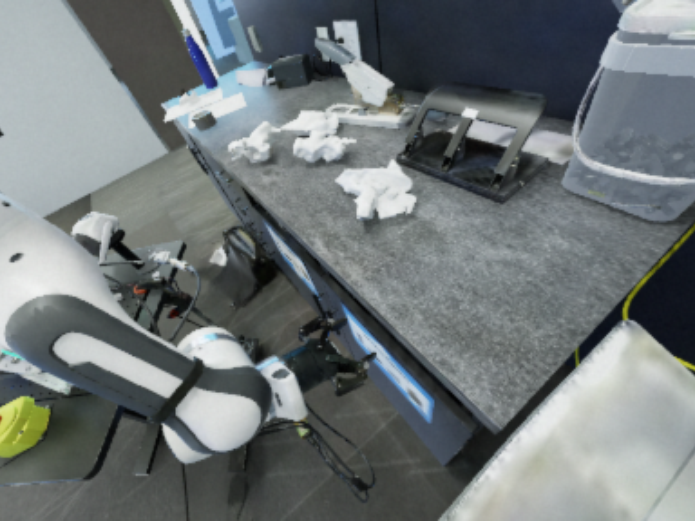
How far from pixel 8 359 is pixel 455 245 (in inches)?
39.27

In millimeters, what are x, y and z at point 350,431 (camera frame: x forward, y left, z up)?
(1101, 0, -673)

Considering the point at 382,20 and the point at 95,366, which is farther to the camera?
the point at 382,20

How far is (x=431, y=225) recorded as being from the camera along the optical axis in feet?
1.79

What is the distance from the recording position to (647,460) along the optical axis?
0.27 meters

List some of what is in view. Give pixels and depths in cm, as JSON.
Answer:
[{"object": "mixed paper cabinet door", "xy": [315, 297], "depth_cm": 84.0}, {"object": "white crumpled paper", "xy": [391, 199], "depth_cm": 56.6}, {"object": "clear bucket", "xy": [632, 142], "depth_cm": 42.0}, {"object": "off-white panel", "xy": [628, 404], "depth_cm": 28.4}, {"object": "black hole punch", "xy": [496, 185], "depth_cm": 55.0}]

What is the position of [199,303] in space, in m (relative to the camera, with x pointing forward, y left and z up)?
(1.651, 0.928, -0.265)

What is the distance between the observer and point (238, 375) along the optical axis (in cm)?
29.6

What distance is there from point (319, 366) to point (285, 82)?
1238mm

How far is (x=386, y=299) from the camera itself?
0.46 m

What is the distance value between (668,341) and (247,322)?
61.26 inches

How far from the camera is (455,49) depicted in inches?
30.19

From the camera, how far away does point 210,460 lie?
1.10 m

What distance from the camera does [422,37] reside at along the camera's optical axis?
0.81 m

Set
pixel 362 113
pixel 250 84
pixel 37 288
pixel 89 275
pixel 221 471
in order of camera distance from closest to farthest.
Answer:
pixel 37 288
pixel 89 275
pixel 362 113
pixel 221 471
pixel 250 84

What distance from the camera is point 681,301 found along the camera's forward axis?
725mm

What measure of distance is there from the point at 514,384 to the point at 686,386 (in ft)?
0.45

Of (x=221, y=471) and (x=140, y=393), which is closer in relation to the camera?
(x=140, y=393)
